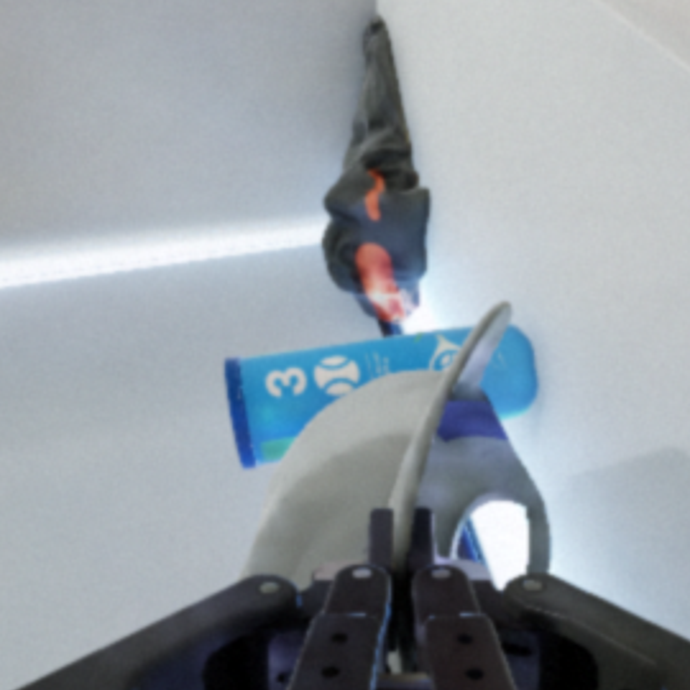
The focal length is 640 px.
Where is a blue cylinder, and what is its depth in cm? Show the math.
Pixel: (233, 384)
Endpoints: (229, 357), (250, 469)
Apparent span = √((250 - 229)² + (469 - 357)²) = 114 px
Physical span ≈ 7.5 cm
Depth = focal length · physical span / apparent span = 640 · 7.5 / 114 = 42.1 cm
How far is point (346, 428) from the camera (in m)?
0.282
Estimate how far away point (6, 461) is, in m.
0.655
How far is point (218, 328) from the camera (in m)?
0.802
